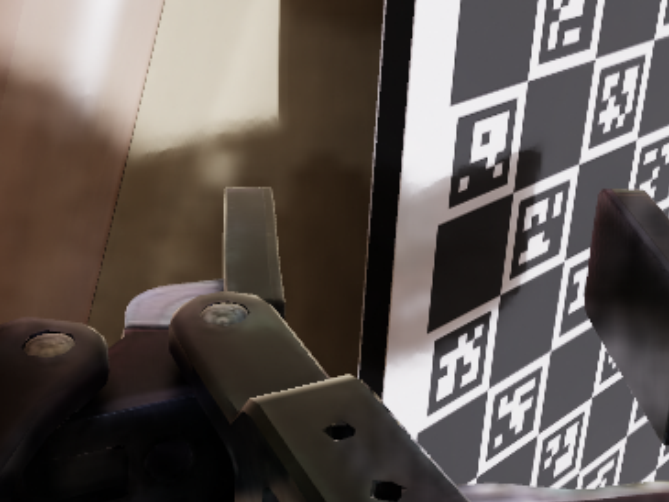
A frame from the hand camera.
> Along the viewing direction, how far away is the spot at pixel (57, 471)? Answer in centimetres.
11.6 cm
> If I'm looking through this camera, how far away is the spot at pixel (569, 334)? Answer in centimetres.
22.2 cm
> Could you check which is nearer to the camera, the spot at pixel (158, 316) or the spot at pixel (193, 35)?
The spot at pixel (158, 316)
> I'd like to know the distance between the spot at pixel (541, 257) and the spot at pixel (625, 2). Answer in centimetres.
4.8 cm
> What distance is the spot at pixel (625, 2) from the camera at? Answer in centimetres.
19.2 cm
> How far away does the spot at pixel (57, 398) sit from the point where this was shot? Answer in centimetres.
10.6 cm
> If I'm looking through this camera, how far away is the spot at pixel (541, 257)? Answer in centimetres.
20.2 cm
